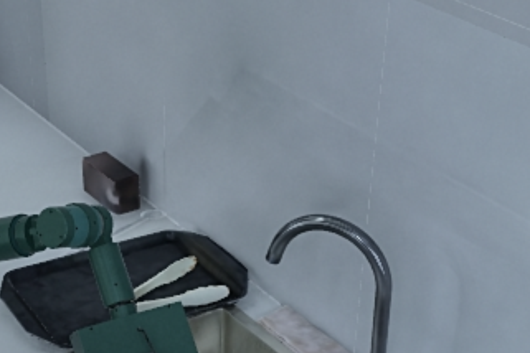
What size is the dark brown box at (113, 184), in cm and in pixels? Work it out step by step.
Actual size ~ 15.7 cm
Edges: (82, 159), (140, 205)
Size in the image = sqrt((140 - 82)**2 + (205 - 159)**2) = 74 px
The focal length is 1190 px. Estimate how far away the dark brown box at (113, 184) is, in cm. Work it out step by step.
Depth = focal length * actual size / size in the image = 1190 * 15.7 / 74 = 252.5 cm
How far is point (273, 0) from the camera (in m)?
1.854
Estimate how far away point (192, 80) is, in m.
2.144
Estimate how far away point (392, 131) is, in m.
1.700
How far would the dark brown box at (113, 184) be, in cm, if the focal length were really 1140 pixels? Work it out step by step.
Depth = focal length * actual size / size in the image = 1140 * 15.7 / 74 = 241.9 cm
